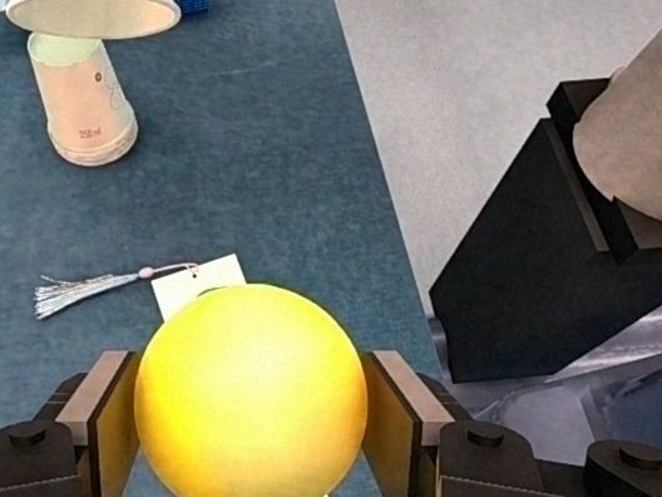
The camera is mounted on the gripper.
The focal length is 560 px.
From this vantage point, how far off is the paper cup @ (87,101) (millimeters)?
419 mm.
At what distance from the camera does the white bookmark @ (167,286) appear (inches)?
16.5 in.
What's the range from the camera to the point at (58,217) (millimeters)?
437 mm.
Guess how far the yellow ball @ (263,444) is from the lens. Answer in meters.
0.095 m.
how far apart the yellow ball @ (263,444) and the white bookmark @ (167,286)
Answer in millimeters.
343 mm.
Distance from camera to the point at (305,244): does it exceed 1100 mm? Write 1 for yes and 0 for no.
0
